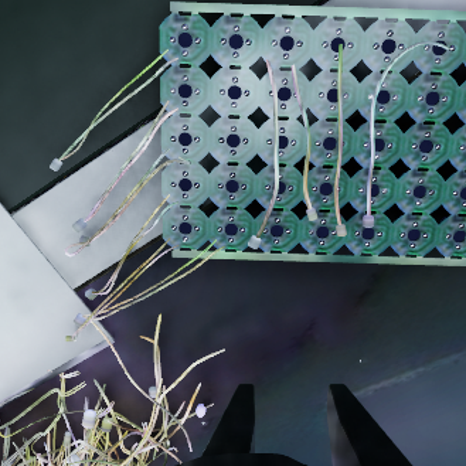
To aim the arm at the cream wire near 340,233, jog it 1.0 in to the right and 0.3 in up.
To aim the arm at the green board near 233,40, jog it 0.6 in to the left and 3.1 in up.
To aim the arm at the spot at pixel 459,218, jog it 2.9 in to the right and 0.4 in up.
